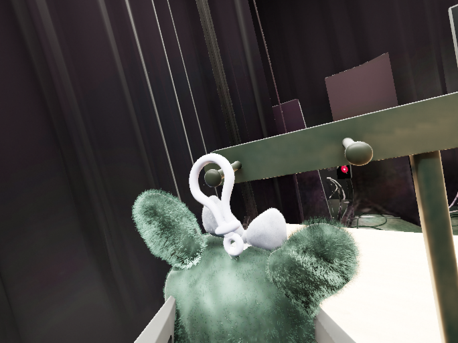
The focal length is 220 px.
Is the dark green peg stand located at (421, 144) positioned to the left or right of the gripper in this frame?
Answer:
right
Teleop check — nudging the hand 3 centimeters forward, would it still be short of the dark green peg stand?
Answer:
no
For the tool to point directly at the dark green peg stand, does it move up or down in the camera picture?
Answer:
up
